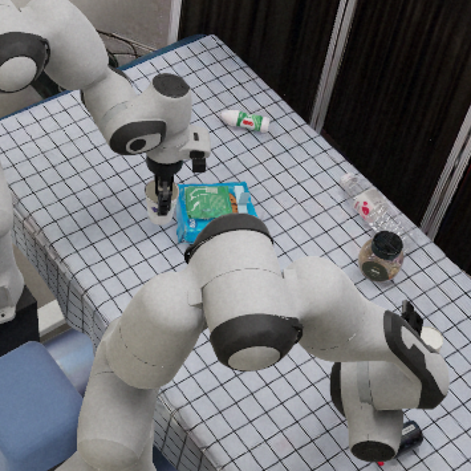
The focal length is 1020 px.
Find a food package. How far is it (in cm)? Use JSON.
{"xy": [208, 195], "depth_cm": 221.4}
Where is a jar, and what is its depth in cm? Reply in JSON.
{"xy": [380, 273], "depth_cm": 213.5}
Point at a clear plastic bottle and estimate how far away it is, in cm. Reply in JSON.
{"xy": [370, 201], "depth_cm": 222.9}
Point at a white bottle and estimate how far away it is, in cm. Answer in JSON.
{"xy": [252, 125], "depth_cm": 240.4}
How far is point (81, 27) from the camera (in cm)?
163.6
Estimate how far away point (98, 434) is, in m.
1.49
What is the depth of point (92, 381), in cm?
155.6
